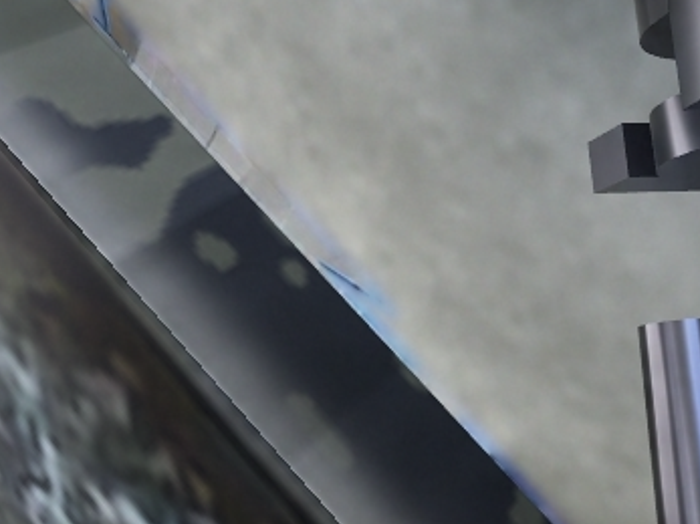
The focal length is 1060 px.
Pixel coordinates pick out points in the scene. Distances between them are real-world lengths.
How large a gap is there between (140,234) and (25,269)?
0.016 metres

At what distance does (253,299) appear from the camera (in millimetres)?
115

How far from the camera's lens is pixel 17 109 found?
0.114 metres

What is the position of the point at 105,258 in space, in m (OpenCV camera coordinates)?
(-0.025, 0.000, 0.109)

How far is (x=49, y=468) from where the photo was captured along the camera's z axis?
135 mm

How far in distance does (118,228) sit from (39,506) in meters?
0.050

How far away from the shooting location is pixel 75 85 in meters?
0.120

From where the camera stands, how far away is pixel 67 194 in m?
0.111

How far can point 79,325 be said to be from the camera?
0.116 m

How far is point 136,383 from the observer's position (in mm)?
115

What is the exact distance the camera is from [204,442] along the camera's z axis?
0.112 metres

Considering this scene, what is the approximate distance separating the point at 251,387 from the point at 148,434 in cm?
1.7

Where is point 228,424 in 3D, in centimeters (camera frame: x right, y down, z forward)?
(-1.2, 1.7, 10.8)

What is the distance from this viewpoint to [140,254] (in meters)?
0.111

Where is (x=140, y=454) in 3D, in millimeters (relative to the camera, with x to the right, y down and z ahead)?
(-24, 22, 120)

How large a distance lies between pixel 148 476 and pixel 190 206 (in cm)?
3.2

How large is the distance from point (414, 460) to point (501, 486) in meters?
0.011
